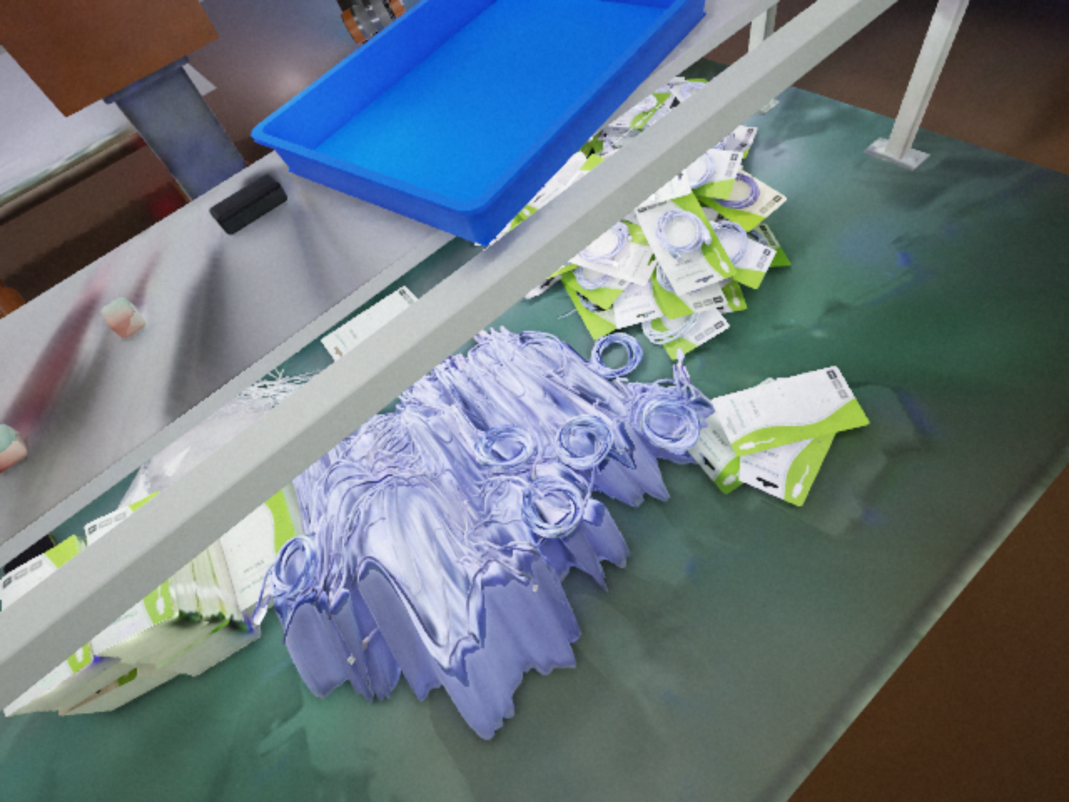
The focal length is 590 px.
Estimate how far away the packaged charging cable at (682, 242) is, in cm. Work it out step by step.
Real size ≈ 10.4 cm
Endpoints: (656, 257), (712, 227)
Size in the image = sqrt((712 - 656)^2 + (257 - 227)^2) = 64 px
Distance from the camera = focal length * real size / size in the image = 590 * 10.4 / 64 = 95.9 cm
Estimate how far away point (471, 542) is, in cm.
74.5
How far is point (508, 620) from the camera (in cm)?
69.6
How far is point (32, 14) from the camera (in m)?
0.826
